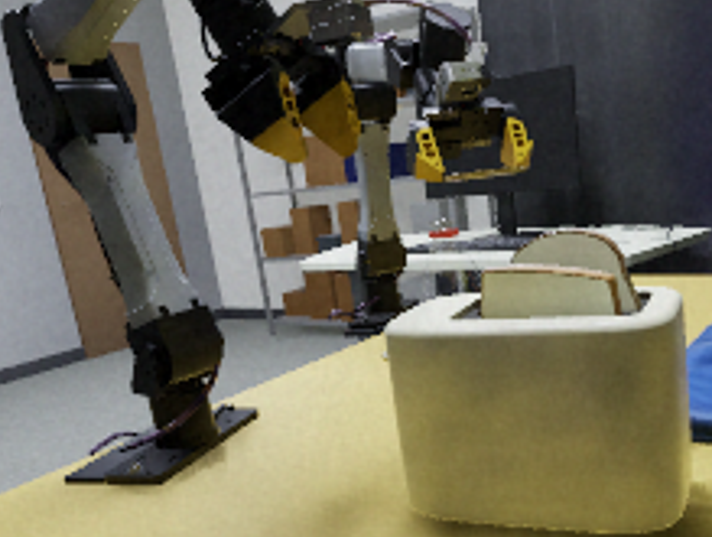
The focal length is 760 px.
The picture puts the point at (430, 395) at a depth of 0.56 meters.
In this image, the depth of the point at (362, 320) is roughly 1.36 meters.
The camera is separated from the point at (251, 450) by 0.83 meters.
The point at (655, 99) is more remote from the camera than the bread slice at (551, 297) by 1.46 meters.
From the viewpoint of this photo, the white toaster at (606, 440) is 0.50 meters away.
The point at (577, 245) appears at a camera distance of 0.55 meters.
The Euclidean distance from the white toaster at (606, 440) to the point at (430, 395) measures 0.13 meters.
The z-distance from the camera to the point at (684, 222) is 2.07 meters.
